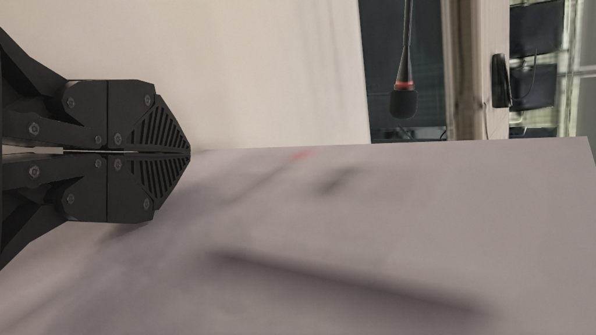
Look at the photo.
farther from lens, the surface at (475, 260) or the surface at (188, 173): surface at (188, 173)
the surface at (474, 334) depth (inches): 3.0
camera-to-surface at (92, 220) distance (inches): 4.8
the surface at (275, 321) z-depth (inches): 3.6
